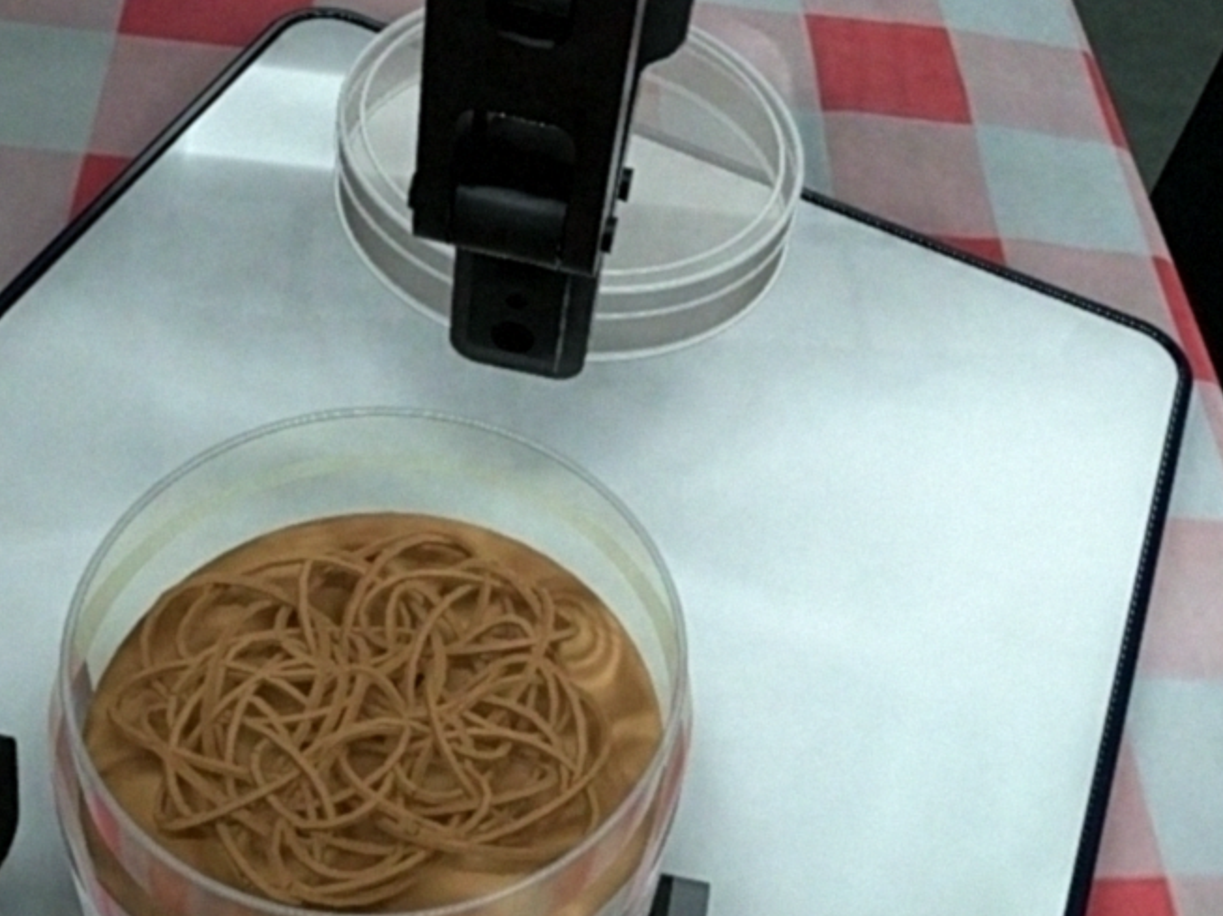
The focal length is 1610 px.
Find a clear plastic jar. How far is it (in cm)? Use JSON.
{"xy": [343, 680], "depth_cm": 21.5}
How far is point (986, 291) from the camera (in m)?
0.369
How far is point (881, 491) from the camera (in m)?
0.324
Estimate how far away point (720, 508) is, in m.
0.312
